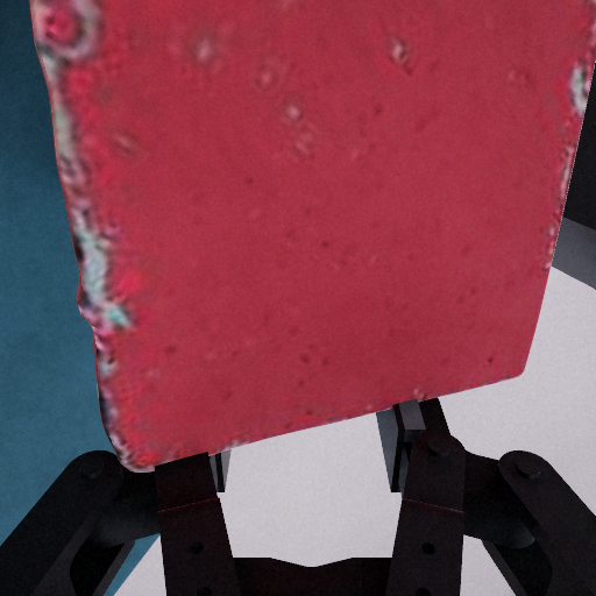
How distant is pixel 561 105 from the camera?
12.3cm

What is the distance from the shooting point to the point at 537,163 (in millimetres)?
128

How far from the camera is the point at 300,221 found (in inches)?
4.47

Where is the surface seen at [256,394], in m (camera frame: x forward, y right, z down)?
(0.128, -0.009, 0.021)

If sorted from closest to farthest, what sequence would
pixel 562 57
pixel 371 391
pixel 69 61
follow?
pixel 69 61 < pixel 562 57 < pixel 371 391

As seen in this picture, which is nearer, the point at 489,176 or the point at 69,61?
the point at 69,61

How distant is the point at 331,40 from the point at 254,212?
0.03 meters

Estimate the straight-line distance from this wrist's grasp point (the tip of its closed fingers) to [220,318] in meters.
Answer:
0.06

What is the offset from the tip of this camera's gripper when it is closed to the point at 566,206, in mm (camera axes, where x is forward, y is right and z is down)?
(223, 179, -86)

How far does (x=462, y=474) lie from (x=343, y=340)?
0.04 meters

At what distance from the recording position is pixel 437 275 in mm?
132

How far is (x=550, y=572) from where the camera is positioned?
0.13 meters

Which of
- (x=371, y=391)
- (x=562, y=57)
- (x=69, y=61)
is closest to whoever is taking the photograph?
(x=69, y=61)

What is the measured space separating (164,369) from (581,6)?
109mm

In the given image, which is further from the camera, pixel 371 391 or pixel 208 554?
pixel 371 391

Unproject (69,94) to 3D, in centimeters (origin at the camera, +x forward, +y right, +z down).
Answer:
(9.0, -3.5, -3.1)

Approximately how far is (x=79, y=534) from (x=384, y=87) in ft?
0.34

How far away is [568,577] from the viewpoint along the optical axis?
0.11m

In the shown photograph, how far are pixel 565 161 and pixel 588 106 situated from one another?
1.145 ft

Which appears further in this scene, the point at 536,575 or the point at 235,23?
the point at 536,575

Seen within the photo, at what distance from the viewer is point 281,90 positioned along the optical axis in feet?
0.33

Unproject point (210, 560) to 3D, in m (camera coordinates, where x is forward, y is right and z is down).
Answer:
(0.102, -0.015, 0.046)

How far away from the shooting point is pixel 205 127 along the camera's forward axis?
0.10 m

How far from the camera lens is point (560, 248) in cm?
47.0

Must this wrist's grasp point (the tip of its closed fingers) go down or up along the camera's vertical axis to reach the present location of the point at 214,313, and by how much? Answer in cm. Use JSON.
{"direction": "up", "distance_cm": 2.1}

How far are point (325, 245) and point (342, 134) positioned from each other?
22 millimetres

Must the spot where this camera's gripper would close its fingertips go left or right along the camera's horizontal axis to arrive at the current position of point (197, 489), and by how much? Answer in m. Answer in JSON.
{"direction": "left", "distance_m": 0.024}
